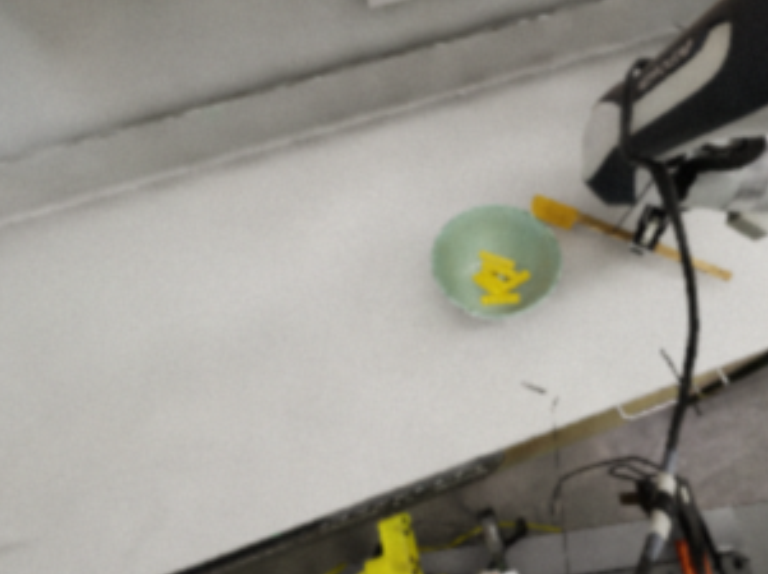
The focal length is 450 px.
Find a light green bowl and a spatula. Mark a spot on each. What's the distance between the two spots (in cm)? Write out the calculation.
Light green bowl: at (465, 233), depth: about 63.5 cm
Spatula: at (562, 213), depth: about 67.3 cm
Gap across the image: about 15.0 cm
Depth gap = 67.3 - 63.5 = 3.8 cm
Straight-line distance = sqrt(gap across the image^2 + depth gap^2) = sqrt(15.0^2 + 3.8^2) = 15.5 cm
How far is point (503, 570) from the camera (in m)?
0.487
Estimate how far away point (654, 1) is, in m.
0.822
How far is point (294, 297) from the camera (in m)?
0.664
